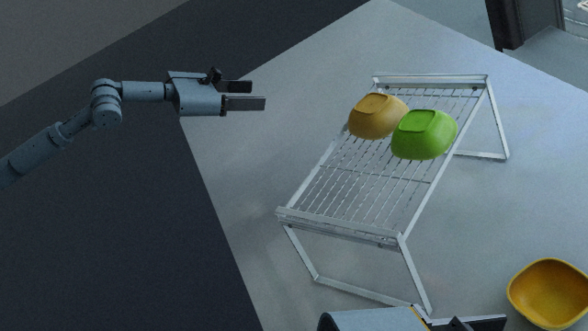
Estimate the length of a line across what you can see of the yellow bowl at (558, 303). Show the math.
Actual span ≈ 9.5 cm
Opposite edges: (525, 266), (578, 319)
Apparent span = √((578 - 525)² + (319 - 266)²) = 75 px
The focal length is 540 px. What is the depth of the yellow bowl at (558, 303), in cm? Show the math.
Distance = focal length × actual span / apparent span = 540 × 9.5 / 75 = 68.4 cm
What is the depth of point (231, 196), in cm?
118.2
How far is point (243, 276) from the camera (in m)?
0.985
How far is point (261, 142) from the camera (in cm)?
128.9
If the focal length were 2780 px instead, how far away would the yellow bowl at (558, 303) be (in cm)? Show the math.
Distance = focal length × actual span / apparent span = 2780 × 9.5 / 75 = 352.1 cm
